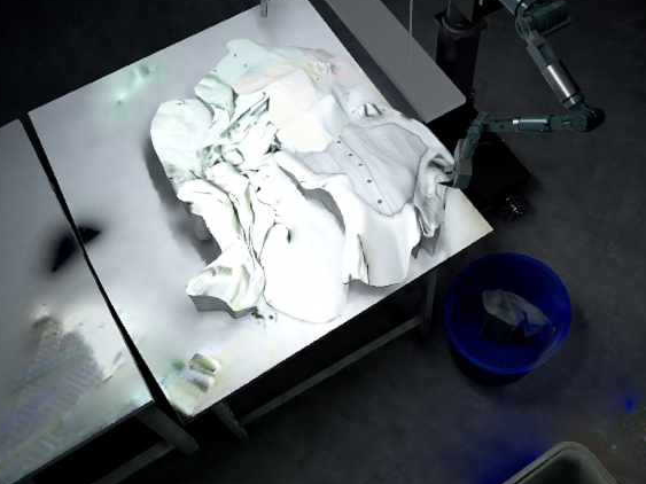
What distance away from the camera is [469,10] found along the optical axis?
2372 millimetres

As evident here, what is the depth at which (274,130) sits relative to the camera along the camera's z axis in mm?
2739

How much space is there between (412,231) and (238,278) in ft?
2.031

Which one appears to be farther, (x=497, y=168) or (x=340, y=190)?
(x=497, y=168)

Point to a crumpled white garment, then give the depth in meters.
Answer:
(243, 186), 2.535 meters

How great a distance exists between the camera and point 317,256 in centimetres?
252.3

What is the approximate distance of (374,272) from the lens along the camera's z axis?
2.420 metres

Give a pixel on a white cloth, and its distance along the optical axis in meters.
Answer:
(302,73), 2.757 meters

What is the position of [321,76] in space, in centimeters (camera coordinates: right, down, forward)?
(-0.5, -67.2, 283.4)

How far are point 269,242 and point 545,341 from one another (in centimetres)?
144.5

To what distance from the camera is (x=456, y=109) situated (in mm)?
2988

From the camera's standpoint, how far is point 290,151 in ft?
8.895

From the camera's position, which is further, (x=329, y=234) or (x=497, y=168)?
(x=497, y=168)

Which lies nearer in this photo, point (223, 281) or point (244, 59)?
point (223, 281)

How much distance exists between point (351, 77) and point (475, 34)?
540 mm

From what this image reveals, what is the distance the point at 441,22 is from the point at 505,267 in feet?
3.786

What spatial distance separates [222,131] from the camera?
2.702 meters

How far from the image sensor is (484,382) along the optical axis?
10.415 feet

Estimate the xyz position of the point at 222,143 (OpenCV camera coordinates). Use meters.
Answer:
(-0.390, -0.379, 2.709)
